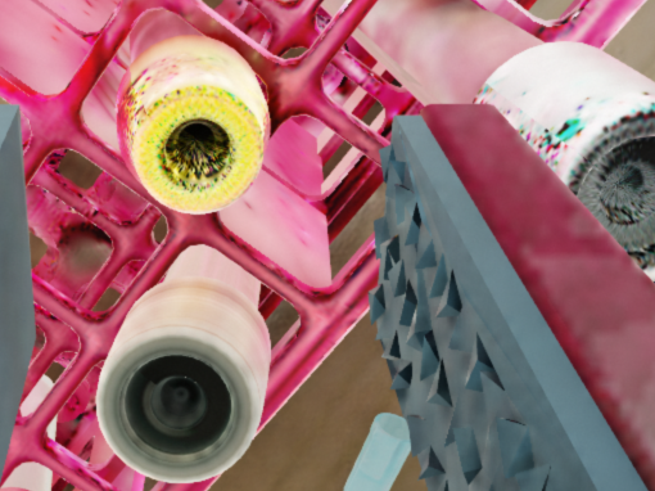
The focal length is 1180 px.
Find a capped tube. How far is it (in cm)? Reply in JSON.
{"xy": [148, 404], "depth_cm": 10.9}
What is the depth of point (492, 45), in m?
0.112
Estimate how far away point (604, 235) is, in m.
0.066
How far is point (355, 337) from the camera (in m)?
0.221
